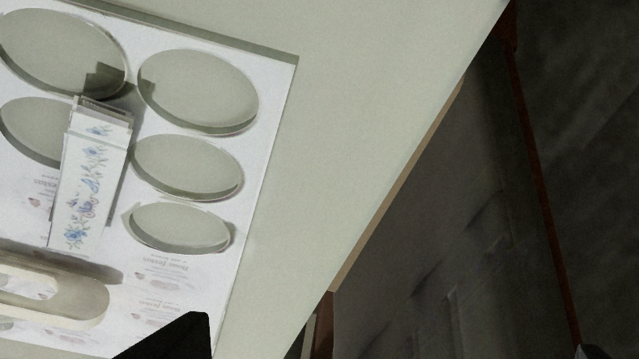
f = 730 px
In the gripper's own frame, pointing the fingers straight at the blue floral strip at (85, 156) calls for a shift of 0.128 m left and 0.046 m down.
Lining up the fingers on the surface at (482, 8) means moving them 0.019 m right and 0.018 m up.
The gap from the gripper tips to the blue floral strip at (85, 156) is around 0.206 m.
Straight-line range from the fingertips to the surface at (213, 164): 0.205 m.
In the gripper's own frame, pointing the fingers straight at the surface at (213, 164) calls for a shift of 0.087 m left and 0.060 m down.
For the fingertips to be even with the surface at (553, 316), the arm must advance 0.322 m.
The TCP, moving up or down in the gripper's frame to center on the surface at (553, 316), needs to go 0.252 m down.
